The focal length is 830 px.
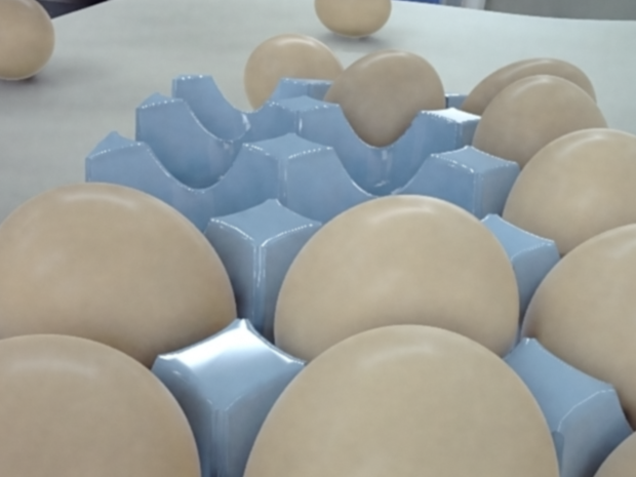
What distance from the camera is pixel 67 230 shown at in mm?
130

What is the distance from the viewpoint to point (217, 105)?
30.0cm

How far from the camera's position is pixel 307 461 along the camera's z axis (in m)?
0.095

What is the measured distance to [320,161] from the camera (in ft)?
0.681

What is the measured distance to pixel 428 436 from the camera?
0.092 m

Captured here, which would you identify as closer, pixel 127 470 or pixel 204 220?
pixel 127 470

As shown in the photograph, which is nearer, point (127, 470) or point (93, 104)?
point (127, 470)

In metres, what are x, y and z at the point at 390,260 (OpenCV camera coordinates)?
(0.011, 0.003, 0.125)

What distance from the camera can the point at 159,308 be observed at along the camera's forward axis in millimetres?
132

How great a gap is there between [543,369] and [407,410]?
0.136 feet

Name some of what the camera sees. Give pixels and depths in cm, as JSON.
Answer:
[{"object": "brown egg", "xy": [22, 27], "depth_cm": 37.0}]

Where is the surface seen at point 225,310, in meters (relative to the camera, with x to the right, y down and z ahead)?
(-0.016, 0.013, 0.145)

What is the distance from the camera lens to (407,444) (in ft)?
0.299

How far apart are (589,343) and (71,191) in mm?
87

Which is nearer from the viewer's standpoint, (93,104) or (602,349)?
(602,349)

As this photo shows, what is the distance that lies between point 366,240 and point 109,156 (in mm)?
100

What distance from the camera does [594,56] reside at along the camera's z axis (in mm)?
542
